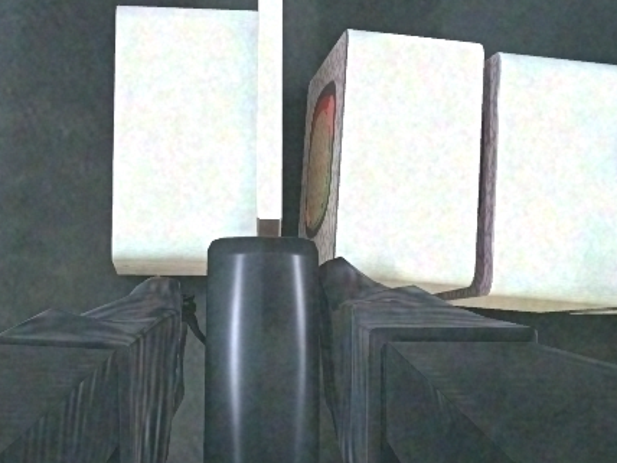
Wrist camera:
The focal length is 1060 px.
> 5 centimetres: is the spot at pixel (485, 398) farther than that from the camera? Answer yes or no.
yes
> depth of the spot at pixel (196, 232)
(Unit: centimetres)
approx. 14.9 centimetres
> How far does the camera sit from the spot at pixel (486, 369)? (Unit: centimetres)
approx. 7.7 centimetres
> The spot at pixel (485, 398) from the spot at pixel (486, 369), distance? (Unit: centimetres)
approx. 0.9 centimetres
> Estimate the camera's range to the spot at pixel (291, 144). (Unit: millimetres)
approx. 192 millimetres
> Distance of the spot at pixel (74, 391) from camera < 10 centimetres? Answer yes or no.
yes
